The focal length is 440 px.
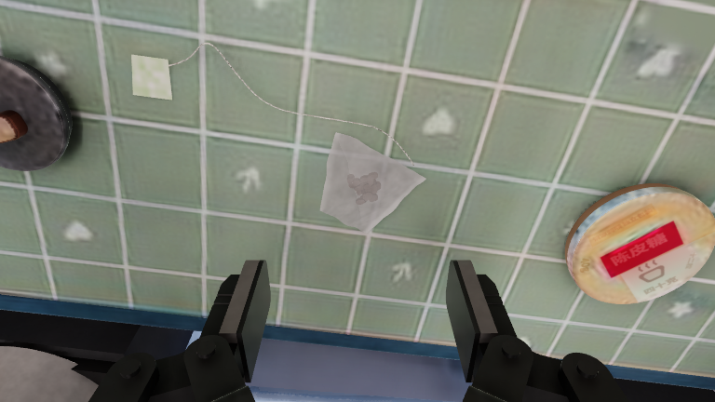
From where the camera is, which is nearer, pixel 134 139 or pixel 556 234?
pixel 134 139

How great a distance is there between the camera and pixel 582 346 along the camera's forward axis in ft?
1.034

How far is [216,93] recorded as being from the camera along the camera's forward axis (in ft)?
0.734

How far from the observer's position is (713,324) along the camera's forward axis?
0.304 meters

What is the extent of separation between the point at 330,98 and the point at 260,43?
43mm

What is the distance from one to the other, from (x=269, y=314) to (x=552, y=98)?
220 millimetres

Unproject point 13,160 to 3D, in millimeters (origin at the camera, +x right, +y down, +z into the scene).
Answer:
(-177, -21, 227)

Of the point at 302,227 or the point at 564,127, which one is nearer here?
the point at 564,127

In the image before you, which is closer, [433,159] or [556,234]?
[433,159]

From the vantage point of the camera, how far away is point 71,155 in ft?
0.792

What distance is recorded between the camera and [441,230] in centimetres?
26.5

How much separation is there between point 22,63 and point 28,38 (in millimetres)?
13

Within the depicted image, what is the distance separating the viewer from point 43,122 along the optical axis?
21.6cm

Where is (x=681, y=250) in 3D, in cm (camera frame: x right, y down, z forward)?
(18.7, 2.9, 25.4)

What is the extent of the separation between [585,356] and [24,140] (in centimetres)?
26.0

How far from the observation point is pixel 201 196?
0.254m

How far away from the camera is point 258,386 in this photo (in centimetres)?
43.0
